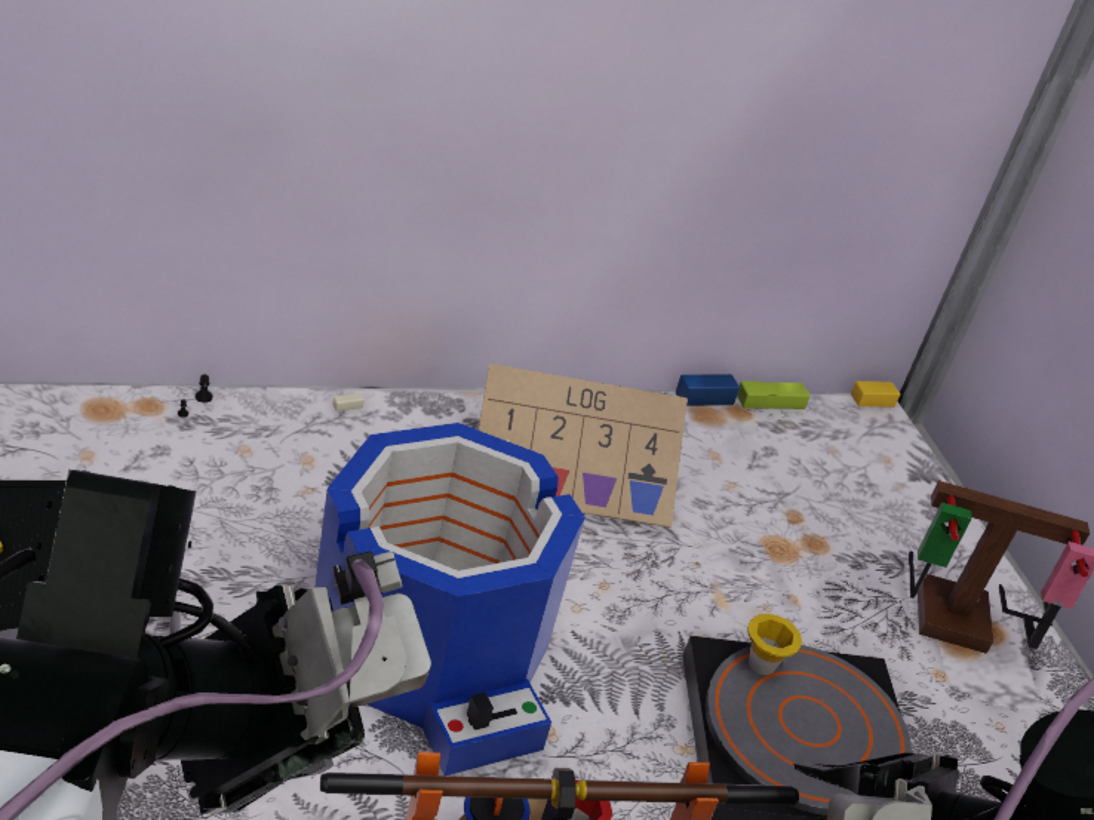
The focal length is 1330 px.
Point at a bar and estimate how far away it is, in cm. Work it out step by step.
Location: (510, 786)
Edges: (320, 782), (558, 789)
Apparent size = √((558 − 320)² + (789 − 782)²) = 238 px
True size ≈ 14.8 cm
Depth = focal length × true size / apparent size = 1330 × 14.8 / 238 = 82.7 cm
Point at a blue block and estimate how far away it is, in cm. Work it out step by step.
Location: (707, 395)
Edges: (675, 389), (737, 389)
Apparent size = 737 − 675 = 62 px
True size ≈ 6.7 cm
Depth = focal length × true size / apparent size = 1330 × 6.7 / 62 = 143.7 cm
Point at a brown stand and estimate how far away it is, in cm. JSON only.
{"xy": [964, 607], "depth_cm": 121.9}
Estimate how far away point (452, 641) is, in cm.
96.3
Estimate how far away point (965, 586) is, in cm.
120.5
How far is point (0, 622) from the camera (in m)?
0.949
